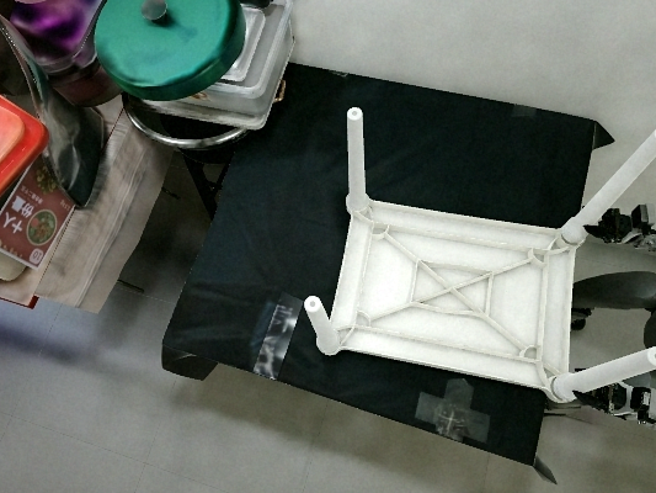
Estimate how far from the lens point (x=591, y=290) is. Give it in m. roughly 1.43 m
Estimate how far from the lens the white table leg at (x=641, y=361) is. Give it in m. roughly 0.74 m
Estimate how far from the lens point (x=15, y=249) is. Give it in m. roughly 1.24 m
